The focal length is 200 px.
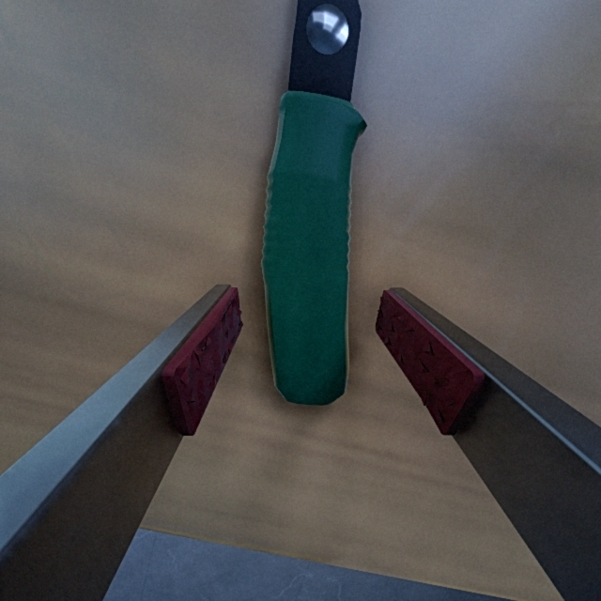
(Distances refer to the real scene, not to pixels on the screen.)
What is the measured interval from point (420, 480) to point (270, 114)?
0.182m

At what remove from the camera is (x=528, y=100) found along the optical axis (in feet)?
0.260

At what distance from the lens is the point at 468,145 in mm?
81

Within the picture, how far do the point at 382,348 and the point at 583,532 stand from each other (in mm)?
72

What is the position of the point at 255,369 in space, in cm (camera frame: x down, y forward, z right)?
(3.2, 9.4, -2.1)

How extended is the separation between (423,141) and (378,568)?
21.6 centimetres

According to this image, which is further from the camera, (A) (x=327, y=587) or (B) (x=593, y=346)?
(A) (x=327, y=587)

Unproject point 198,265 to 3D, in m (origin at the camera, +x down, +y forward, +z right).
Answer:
(-0.015, 0.086, -0.043)

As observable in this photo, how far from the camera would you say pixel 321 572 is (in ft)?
3.561

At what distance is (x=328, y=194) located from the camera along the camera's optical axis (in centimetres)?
6.6

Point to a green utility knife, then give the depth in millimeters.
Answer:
[290,257], 69 millimeters

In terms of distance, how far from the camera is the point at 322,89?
2.66 inches

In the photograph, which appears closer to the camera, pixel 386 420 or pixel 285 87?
pixel 285 87

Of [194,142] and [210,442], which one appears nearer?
[194,142]

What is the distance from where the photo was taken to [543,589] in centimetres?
12.0

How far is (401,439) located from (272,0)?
188mm

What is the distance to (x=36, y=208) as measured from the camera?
0.265 feet

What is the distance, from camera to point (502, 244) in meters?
0.088
